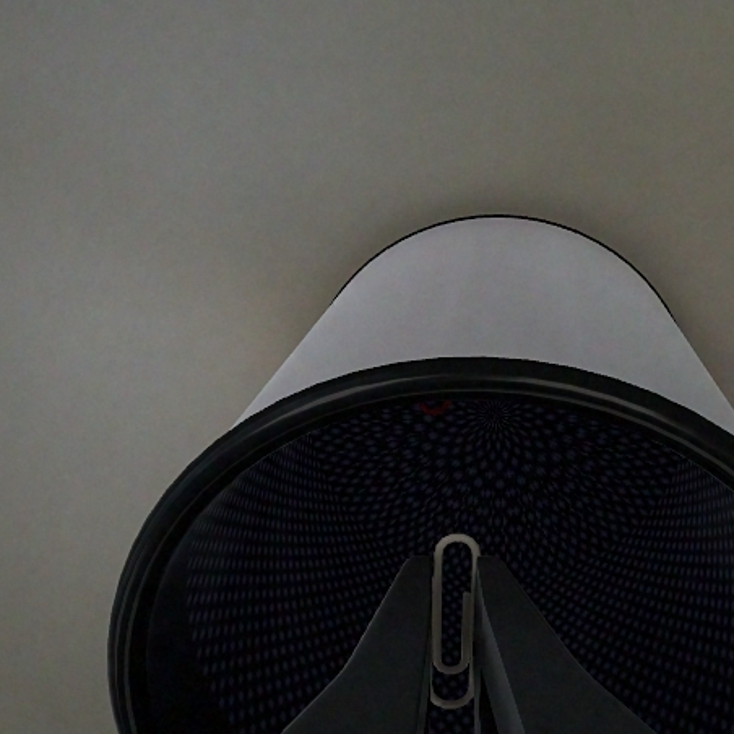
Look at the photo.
> How far does the camera sit from pixel (x=437, y=712)? Reply in plain English.
Approximately 0.152 m.
> Calculate the distance from pixel (x=539, y=642) to pixel (x=572, y=304). Reply in plain English.
Estimated: 0.044 m.
> Give the depth of pixel (x=288, y=561) relative to the camera. Reply in plain English.
About 0.158 m from the camera.
